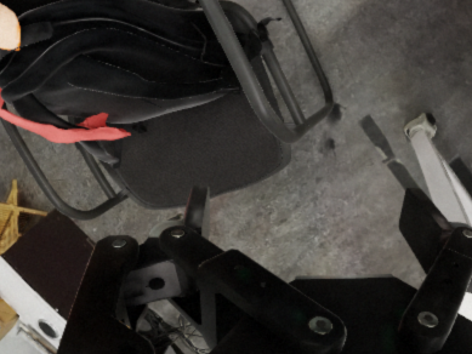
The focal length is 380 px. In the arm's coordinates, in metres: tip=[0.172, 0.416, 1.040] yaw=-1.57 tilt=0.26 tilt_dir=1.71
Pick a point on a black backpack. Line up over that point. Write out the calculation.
Black backpack: pixel (108, 28)
Where the gripper would land: (342, 38)
Gap right in the picture ≈ -0.282 m
Gap up in the picture ≈ 0.065 m
Picture right, in the arm's axes = (cos(yaw), sin(yaw)) = (cos(-1.57), sin(-1.57)) = (0.001, -1.000)
Picture up, in the arm's axes = (-sin(yaw), cos(yaw)) = (1.000, 0.001)
Move = gap right * picture right + gap up * picture up = -0.282 * (0.001, -1.000) + 0.065 * (1.000, 0.001) = (0.065, 0.282) m
New position = tip + move = (0.172, 0.416) + (0.065, 0.282) = (0.237, 0.698) m
Distance to move = sqrt(0.065^2 + 0.282^2) = 0.289 m
Lined up to begin with (within 0.02 m)? 0.289 >= 0.02, so no
